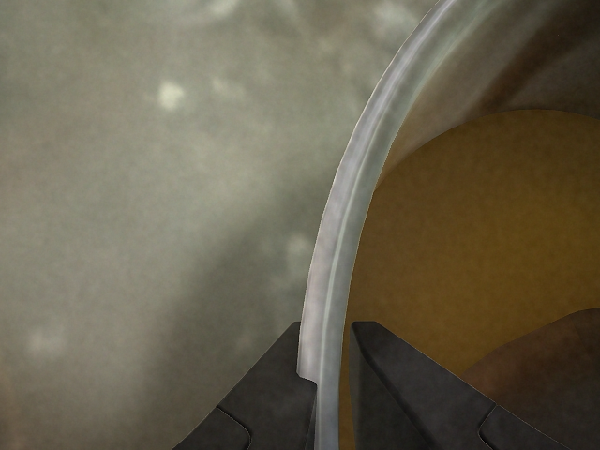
The depth of the spot at (x=411, y=147) is 0.152 m.
The depth of the spot at (x=458, y=422) is 0.070 m.
The depth of the spot at (x=580, y=312) is 0.166 m.
The depth of the spot at (x=241, y=397) is 0.076 m.
The depth of the spot at (x=539, y=157) is 0.171 m.
The depth of the spot at (x=533, y=120) is 0.172 m.
Looking through the camera, the spot at (x=483, y=310) is about 0.158 m away.
